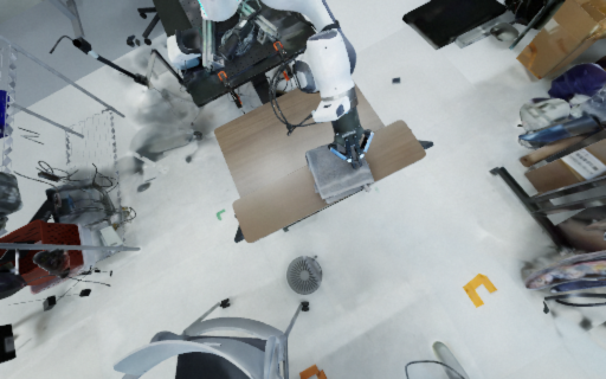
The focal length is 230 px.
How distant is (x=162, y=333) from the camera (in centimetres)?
90.9

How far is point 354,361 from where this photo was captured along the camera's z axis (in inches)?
51.67

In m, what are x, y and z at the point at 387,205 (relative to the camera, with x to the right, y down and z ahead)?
(0.551, 0.104, 1.512)

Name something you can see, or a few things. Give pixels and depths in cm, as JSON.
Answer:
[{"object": "chair", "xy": [187, 348], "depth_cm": 75.6}]

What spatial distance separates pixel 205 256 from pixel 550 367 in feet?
6.655

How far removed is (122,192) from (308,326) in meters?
1.703

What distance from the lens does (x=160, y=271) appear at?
1608 mm

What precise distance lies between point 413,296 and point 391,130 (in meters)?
1.073

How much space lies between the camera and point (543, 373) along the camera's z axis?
1.186 m

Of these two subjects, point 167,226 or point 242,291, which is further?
point 167,226

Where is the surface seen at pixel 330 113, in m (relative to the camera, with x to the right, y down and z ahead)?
(0.065, -0.179, 0.544)

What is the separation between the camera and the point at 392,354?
1.296 m

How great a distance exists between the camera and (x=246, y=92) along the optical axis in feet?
6.246

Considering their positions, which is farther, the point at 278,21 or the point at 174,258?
the point at 174,258

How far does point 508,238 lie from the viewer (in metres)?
1.367

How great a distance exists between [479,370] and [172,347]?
150.2 centimetres

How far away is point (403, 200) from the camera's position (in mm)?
1507
